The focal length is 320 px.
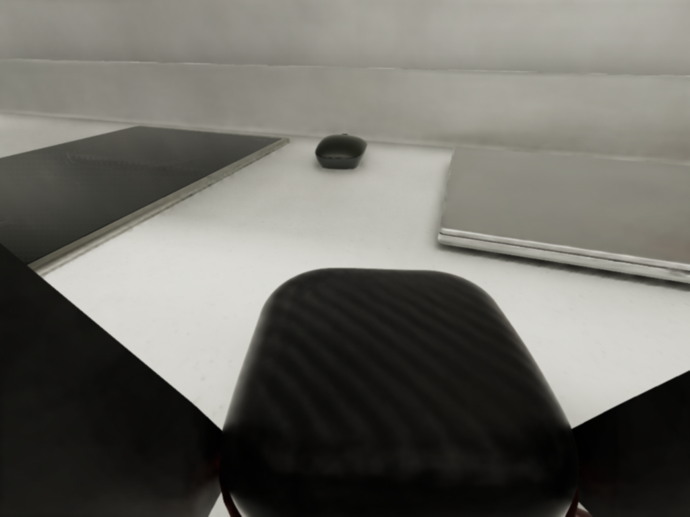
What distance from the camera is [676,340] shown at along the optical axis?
0.539ft

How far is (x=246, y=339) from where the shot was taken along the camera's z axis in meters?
0.163

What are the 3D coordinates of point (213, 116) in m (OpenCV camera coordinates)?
(-0.239, -0.259, 0.580)

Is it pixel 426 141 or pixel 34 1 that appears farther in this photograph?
pixel 34 1

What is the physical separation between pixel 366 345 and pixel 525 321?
142 millimetres

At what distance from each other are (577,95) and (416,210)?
316 millimetres

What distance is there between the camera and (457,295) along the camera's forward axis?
0.285 ft

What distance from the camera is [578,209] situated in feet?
0.817

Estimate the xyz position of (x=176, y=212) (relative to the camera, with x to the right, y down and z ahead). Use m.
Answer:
(-0.153, -0.042, 0.288)

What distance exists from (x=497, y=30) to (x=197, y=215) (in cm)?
44.2

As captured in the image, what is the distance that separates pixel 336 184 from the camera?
0.349 metres

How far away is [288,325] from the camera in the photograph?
7.8 cm

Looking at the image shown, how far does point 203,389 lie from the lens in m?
0.139

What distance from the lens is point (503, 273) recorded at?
21.2 cm

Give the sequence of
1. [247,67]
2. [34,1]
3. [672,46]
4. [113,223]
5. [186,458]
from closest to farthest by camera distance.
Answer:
[186,458] → [113,223] → [672,46] → [247,67] → [34,1]

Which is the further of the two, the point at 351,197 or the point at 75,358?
the point at 351,197

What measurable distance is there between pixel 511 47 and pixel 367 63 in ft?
0.641
